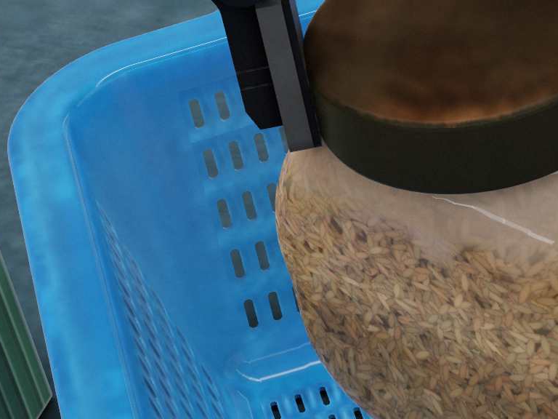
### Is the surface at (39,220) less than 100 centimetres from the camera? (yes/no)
Yes

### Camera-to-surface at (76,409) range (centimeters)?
46.2

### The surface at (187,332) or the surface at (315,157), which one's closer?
surface at (315,157)

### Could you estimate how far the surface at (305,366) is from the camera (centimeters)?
61.0

